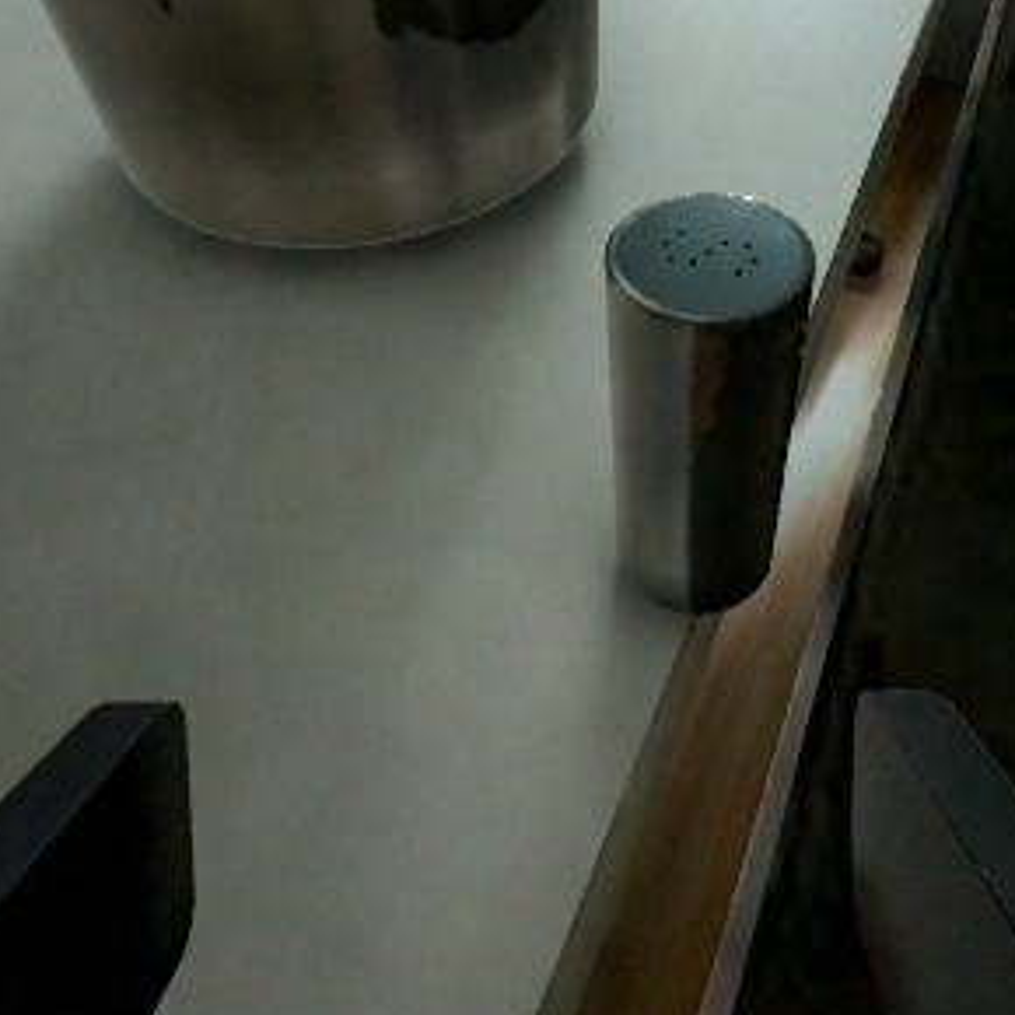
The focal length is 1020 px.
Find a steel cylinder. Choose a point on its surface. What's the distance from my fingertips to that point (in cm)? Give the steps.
Where the fingertips would meet: at (531, 787), depth ≈ 8.7 cm
Steel cylinder: at (712, 295), depth ≈ 15.0 cm
Forward = object depth - fingertip depth = 15.0 - 8.7 = 6.3 cm
Right of the fingertips ≈ 2.3 cm
Down from the fingertips ≈ -4.6 cm
Straight-line distance = √(forward² + right² + down²) = √(6.3² + 2.3² + (-4.6)²) = 8.1 cm
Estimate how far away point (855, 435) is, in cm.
118.2
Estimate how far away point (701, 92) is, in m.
0.340
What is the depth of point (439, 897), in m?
0.169
